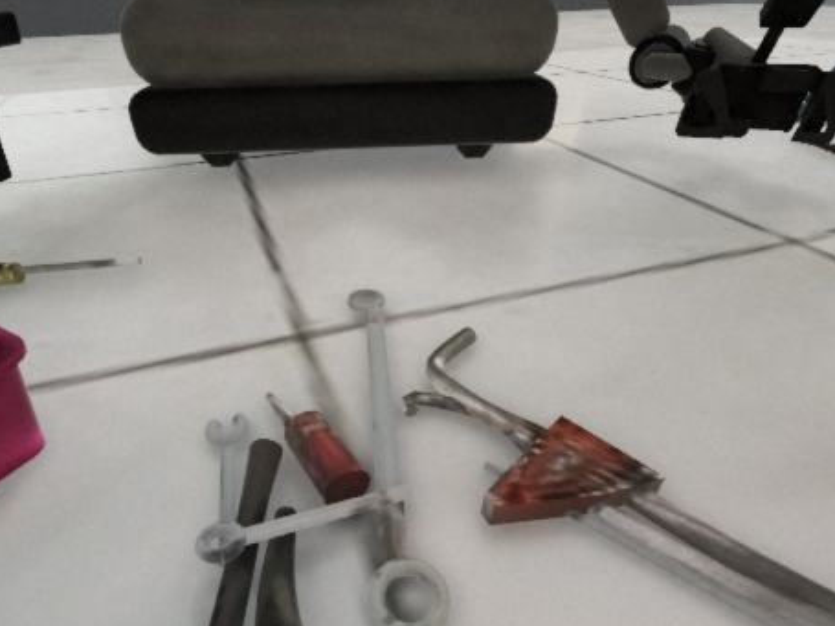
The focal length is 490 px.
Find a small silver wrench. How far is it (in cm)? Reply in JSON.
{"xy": [279, 529], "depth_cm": 19.7}
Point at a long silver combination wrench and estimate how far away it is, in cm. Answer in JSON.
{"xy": [395, 518], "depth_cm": 21.4}
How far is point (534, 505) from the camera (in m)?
0.211
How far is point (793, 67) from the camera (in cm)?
50.6
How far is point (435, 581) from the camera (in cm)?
19.0
